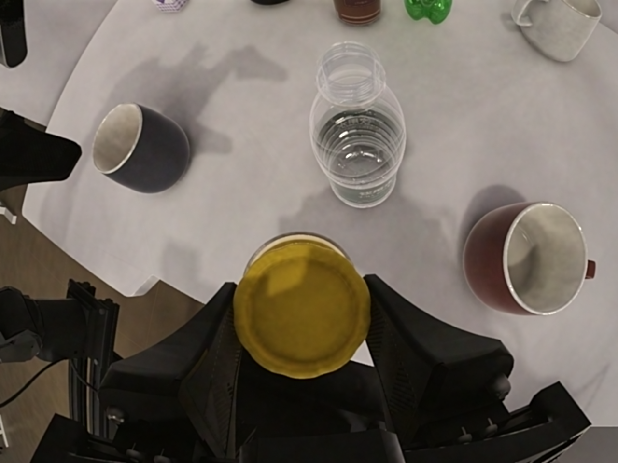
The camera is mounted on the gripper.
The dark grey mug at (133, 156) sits 9.2 in from the camera.
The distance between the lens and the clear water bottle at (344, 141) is 5.4 in.
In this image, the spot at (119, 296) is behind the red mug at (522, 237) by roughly 38.7 in.
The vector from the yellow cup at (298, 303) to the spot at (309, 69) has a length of 11.3 in.
